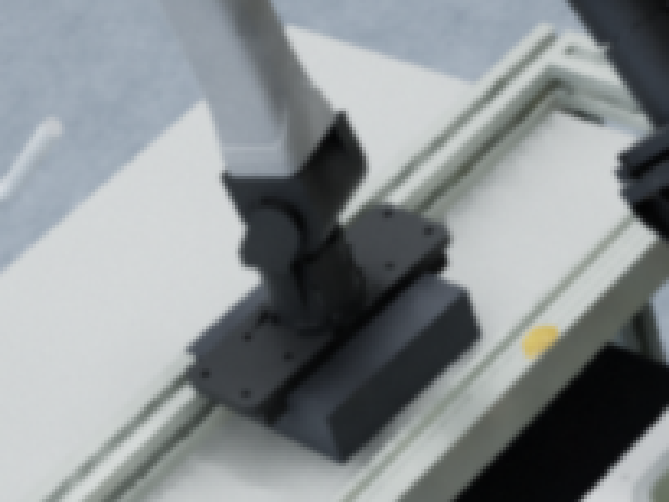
As far as I can tell, the point at x=207, y=50 is 1.79 m from the camera.
Going straight from the point at x=533, y=347 to the point at x=523, y=210 covers 0.21 m.
The point at x=37, y=399 has a depth from the camera of 2.05 m.
The point at x=383, y=115 appears at a camera distance of 2.19 m.
